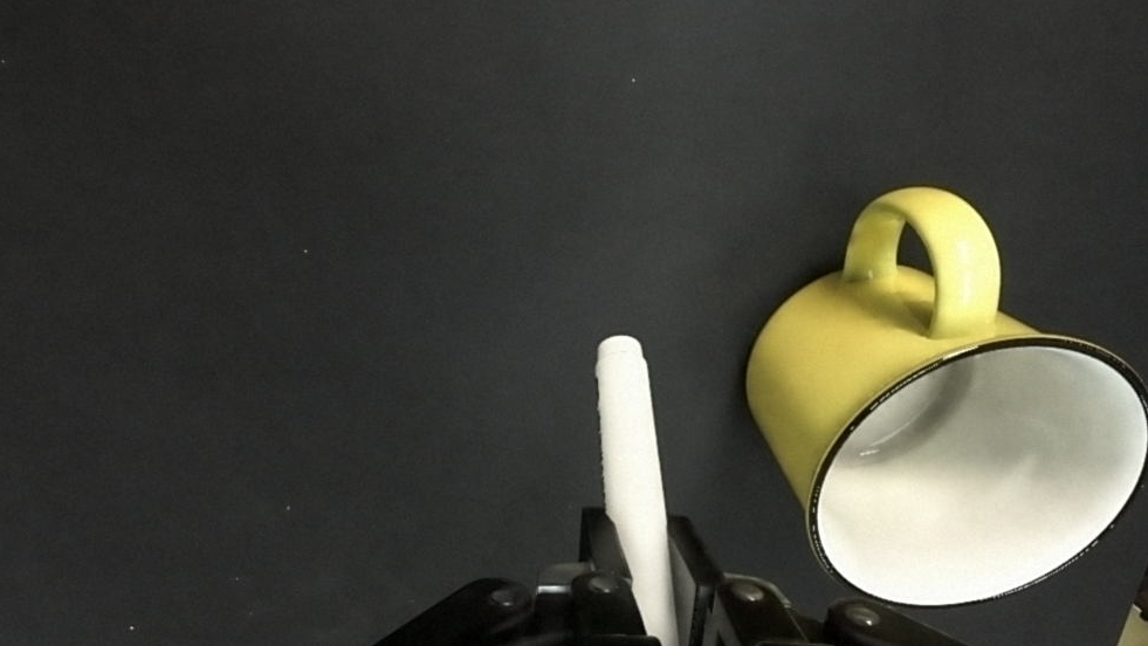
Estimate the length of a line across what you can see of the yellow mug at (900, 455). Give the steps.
Physical size ~ 8.3 cm
Endpoints: (811, 545), (1030, 327)
Size in pixels = sqrt((1030 - 811)**2 + (545 - 327)**2) = 309 px
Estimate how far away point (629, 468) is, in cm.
16.3
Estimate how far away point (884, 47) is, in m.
0.219
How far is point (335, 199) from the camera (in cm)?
24.0
